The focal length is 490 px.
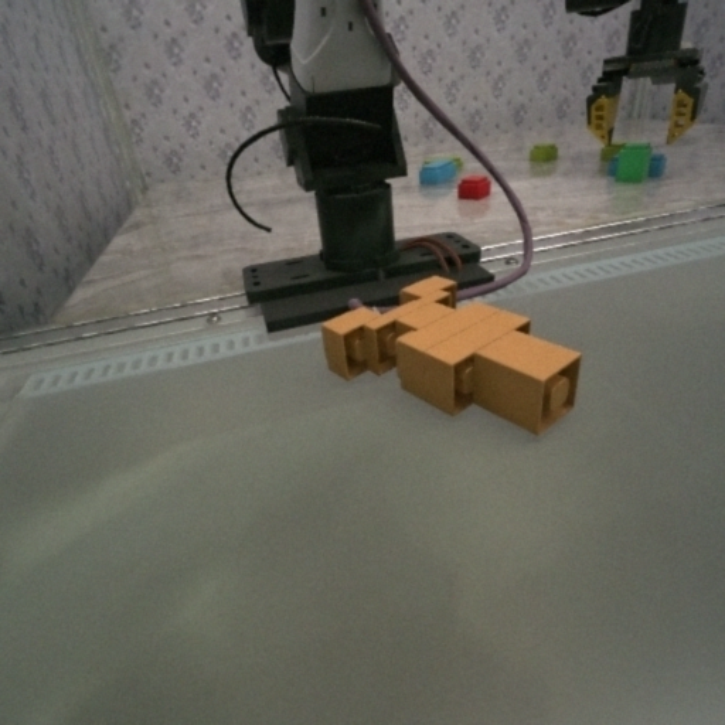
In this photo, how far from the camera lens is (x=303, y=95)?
33.7cm

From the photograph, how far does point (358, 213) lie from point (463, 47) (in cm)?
94.2

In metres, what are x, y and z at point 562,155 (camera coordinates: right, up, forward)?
(0.348, 0.360, 0.848)

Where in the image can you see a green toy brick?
(630, 162)

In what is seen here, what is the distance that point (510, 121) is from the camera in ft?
3.870

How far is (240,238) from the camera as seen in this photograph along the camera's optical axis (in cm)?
59.1

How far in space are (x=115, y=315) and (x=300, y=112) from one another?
0.233m

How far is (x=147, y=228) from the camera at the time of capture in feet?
2.240

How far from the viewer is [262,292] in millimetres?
379

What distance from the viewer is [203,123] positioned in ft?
3.367

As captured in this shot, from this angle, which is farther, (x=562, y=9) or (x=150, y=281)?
(x=562, y=9)

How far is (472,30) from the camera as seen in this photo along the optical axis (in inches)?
41.99

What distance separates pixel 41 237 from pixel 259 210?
279 millimetres

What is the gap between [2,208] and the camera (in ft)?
1.547

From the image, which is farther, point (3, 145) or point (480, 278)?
point (3, 145)

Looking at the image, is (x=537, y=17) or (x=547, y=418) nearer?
(x=547, y=418)

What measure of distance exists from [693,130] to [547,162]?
0.359m

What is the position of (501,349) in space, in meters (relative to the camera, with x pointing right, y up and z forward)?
(0.069, 0.007, 0.240)
